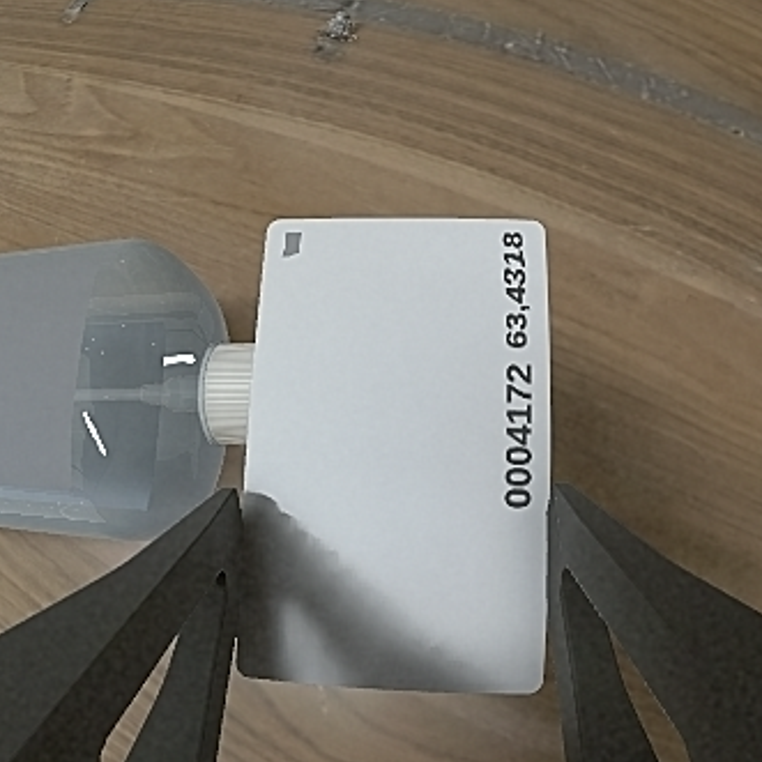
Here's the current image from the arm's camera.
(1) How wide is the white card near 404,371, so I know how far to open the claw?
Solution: 5.4 cm
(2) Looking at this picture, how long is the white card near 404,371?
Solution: 8.7 cm
